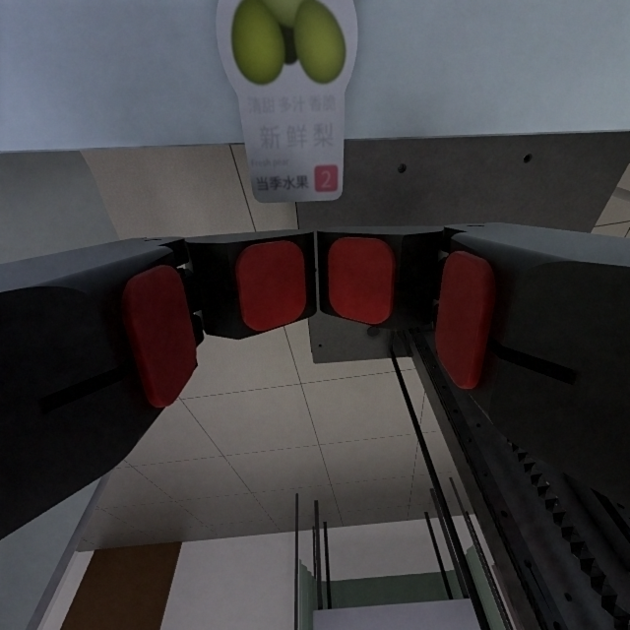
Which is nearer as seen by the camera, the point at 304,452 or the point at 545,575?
the point at 545,575

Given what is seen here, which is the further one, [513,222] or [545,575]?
[513,222]

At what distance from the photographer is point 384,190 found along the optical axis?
454 millimetres

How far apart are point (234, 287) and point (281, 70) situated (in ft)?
0.242

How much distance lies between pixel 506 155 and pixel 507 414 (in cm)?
50.8

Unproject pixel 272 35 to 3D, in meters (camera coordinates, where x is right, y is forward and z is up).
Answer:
(-0.013, 0.090, 0.087)

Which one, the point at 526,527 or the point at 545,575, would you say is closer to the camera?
the point at 545,575

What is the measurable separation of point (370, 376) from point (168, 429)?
3.734 ft

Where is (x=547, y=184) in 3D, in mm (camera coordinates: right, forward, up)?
(367, 458, 206)

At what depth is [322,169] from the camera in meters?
0.115

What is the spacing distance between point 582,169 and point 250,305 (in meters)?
0.592

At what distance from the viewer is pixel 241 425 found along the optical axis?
5.238ft

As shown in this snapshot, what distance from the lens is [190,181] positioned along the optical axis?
81.0 centimetres

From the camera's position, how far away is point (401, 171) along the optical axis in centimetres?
43.9

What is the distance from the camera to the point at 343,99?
10.1 centimetres

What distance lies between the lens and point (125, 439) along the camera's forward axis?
0.063m

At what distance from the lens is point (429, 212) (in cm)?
47.8

